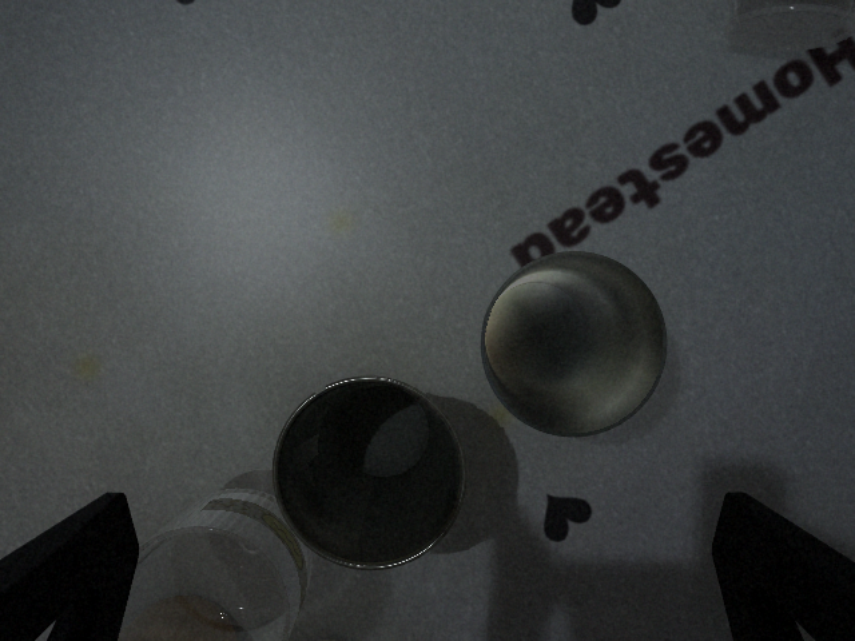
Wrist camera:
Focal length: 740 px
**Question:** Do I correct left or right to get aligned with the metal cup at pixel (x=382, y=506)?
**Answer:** Left.

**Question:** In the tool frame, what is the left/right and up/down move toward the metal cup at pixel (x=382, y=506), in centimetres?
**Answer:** 2.2 centimetres to the left; 16.7 centimetres down.

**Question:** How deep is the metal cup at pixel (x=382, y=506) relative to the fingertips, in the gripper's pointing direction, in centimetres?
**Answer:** About 17.7 centimetres.

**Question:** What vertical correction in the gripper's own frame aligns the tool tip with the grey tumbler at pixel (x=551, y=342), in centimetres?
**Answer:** 11.7 centimetres down.

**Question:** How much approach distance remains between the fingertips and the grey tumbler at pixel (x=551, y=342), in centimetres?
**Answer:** About 25.0 centimetres.

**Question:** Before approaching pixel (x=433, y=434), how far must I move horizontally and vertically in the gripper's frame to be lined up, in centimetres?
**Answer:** 0.3 centimetres to the right; 14.8 centimetres down.

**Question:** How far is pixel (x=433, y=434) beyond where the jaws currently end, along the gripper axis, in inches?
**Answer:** About 8.3 inches.

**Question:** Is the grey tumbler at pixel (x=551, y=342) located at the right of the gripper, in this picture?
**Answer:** Yes.

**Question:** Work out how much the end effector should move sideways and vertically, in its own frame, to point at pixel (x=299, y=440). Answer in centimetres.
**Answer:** 5.6 centimetres to the left; 11.7 centimetres down.

